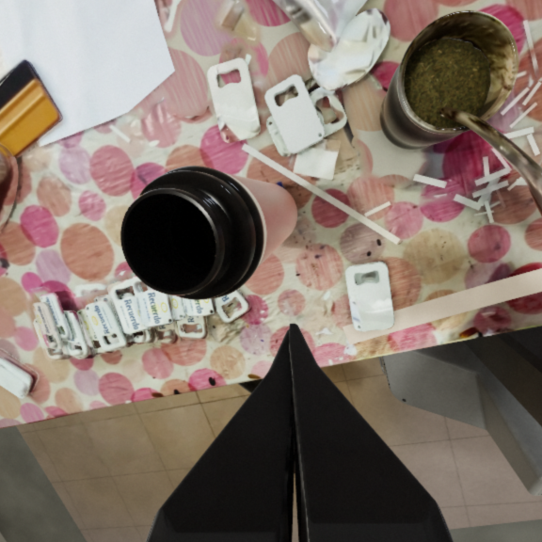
The gripper tips — how far from the pink thermos @ 190,226?
1) 0.209 meters 2) 0.132 meters
2
How far left/right, up/down and in/out from the fingertips is the blank bottle opener @ 306,129?
1) 0.017 meters to the right, 0.077 meters up, 0.231 meters forward 2) 0.017 meters to the right, 0.077 meters down, 0.231 meters forward
1
Is the long paper strip @ 409,316 further left than the gripper is?
1) Yes 2) No
2
To point the jaws dead-on at the spot at pixel 388,107, how much should they move horizontally and vertically in the tool frame?
1) 0.084 meters to the left, 0.095 meters up 2) 0.084 meters to the right, 0.095 meters up 3) 0.084 meters to the left, 0.095 meters down 4) 0.084 meters to the right, 0.095 meters down
2
Side offset from my fingertips to the spot at pixel 133,230?
1) 0.079 meters to the left 2) 0.079 meters to the right
1
